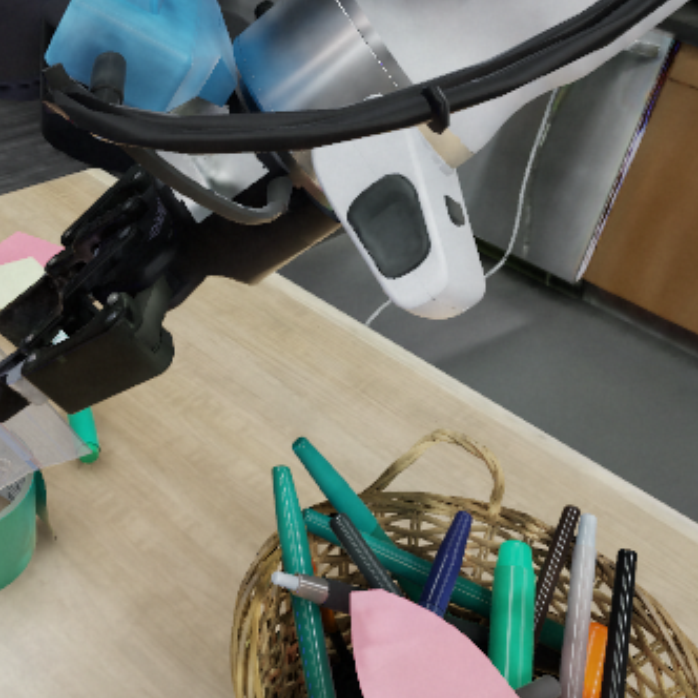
closer: the spot at pixel (291, 669) or the spot at pixel (236, 429)	the spot at pixel (291, 669)
greater camera distance (the spot at pixel (556, 55), the spot at pixel (118, 579))	the spot at pixel (118, 579)
less depth (the spot at pixel (419, 516) vs the spot at pixel (167, 497))	the spot at pixel (419, 516)
distance camera to the spot at pixel (289, 324)	26.8 inches
Distance (the spot at pixel (419, 516), the spot at pixel (556, 55))	9.5 inches
the spot at pixel (167, 497) distance from the spot at pixel (118, 579)	2.5 inches
